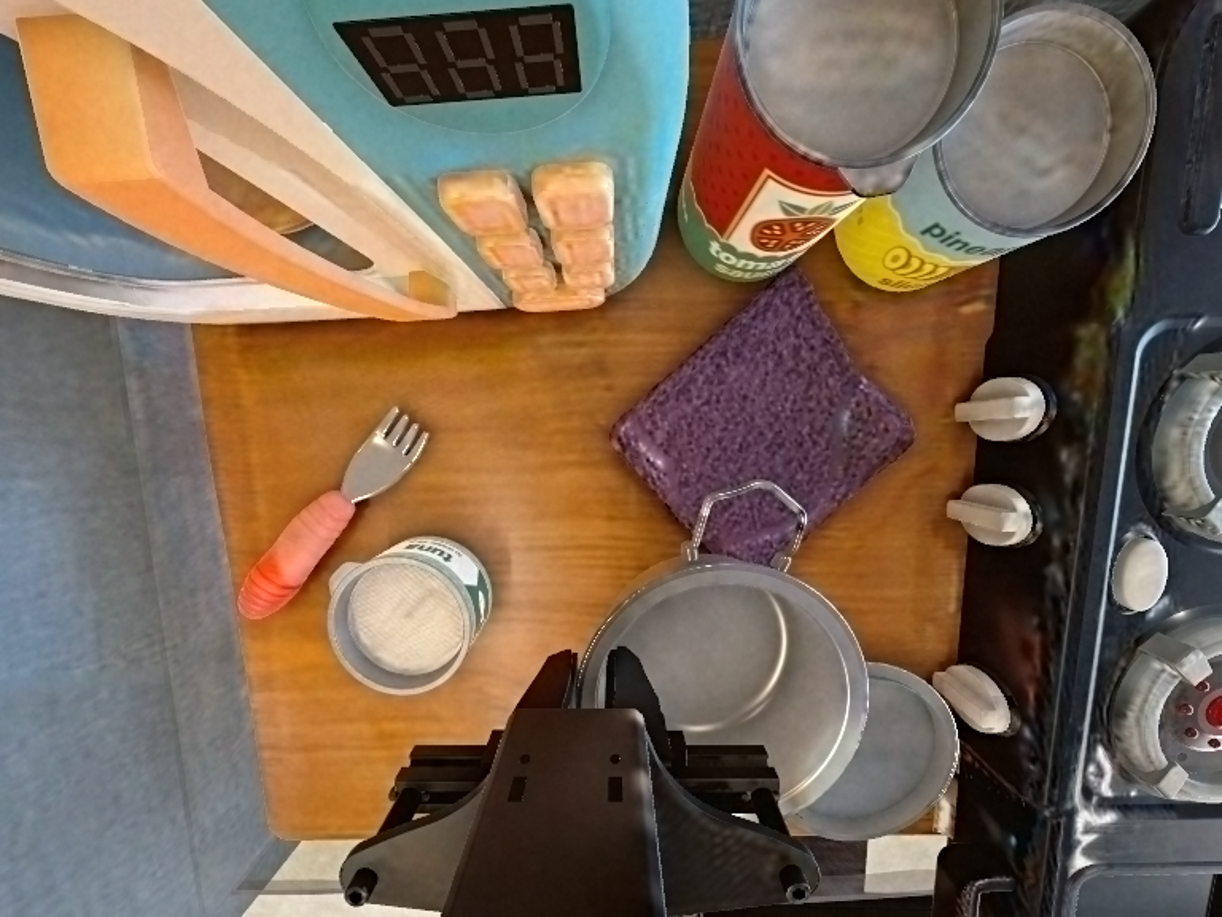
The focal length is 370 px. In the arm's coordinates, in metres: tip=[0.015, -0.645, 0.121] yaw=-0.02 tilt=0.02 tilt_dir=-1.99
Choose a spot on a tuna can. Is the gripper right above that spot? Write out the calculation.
Tuna can: at (382, 636)
Spot straight below the gripper: (598, 602)
Gap right in the image ~ -0.101 m
Gap up in the image ~ -0.004 m
Image right, in the arm's axes = (cos(yaw), sin(yaw)) = (cos(-0.02), sin(-0.02)) = (1.000, -0.020)
Image up, in the arm's axes = (-sin(yaw), cos(yaw)) = (0.020, 1.000)
Move = gap right * image right + gap up * image up = -0.101 * (1.000, -0.020) + (-0.004) * (0.020, 1.000) = (-0.101, -0.002) m
Target = tip + move = (0.015, -0.645) + (-0.101, -0.002) = (-0.086, -0.647) m
Distance to move = sqrt((-0.101)**2 + (-0.002)**2) = 0.101 m
Lined up (within 0.02 m)? 0.101 >= 0.02, so no
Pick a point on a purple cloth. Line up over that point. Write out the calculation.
Purple cloth: at (790, 432)
Spot straight below the gripper: (598, 602)
Gap right in the image ~ 0.092 m
Gap up in the image ~ 0.091 m
Image right, in the arm's axes = (cos(yaw), sin(yaw)) = (cos(-0.02), sin(-0.02)) = (1.000, -0.020)
Image up, in the arm's axes = (-sin(yaw), cos(yaw)) = (0.020, 1.000)
Move = gap right * image right + gap up * image up = 0.092 * (1.000, -0.020) + 0.091 * (0.020, 1.000) = (0.094, 0.089) m
Target = tip + move = (0.015, -0.645) + (0.094, 0.089) = (0.109, -0.556) m
Distance to move = sqrt(0.094**2 + 0.089**2) = 0.129 m
Lined up already (within 0.02 m)? 0.129 >= 0.02, so no
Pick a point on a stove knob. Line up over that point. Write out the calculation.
Stove knob: at (993, 401)
Spot straight below the gripper: (598, 602)
Gap right in the image ~ 0.174 m
Gap up in the image ~ 0.104 m
Image right, in the arm's axes = (cos(yaw), sin(yaw)) = (cos(-0.02), sin(-0.02)) = (1.000, -0.020)
Image up, in the arm's axes = (-sin(yaw), cos(yaw)) = (0.020, 1.000)
Move = gap right * image right + gap up * image up = 0.174 * (1.000, -0.020) + 0.104 * (0.020, 1.000) = (0.176, 0.101) m
Target = tip + move = (0.015, -0.645) + (0.176, 0.101) = (0.191, -0.544) m
Distance to move = sqrt(0.176**2 + 0.101**2) = 0.203 m
Lined up already (within 0.02 m)? 0.203 >= 0.02, so no
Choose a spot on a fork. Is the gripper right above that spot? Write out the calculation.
Fork: at (301, 532)
Spot straight below the gripper: (598, 602)
Gap right in the image ~ -0.140 m
Gap up in the image ~ 0.044 m
Image right, in the arm's axes = (cos(yaw), sin(yaw)) = (cos(-0.02), sin(-0.02)) = (1.000, -0.020)
Image up, in the arm's axes = (-sin(yaw), cos(yaw)) = (0.020, 1.000)
Move = gap right * image right + gap up * image up = -0.140 * (1.000, -0.020) + 0.044 * (0.020, 1.000) = (-0.139, 0.047) m
Target = tip + move = (0.015, -0.645) + (-0.139, 0.047) = (-0.124, -0.598) m
Distance to move = sqrt((-0.139)**2 + 0.047**2) = 0.147 m
Lined up (within 0.02 m)? 0.147 >= 0.02, so no
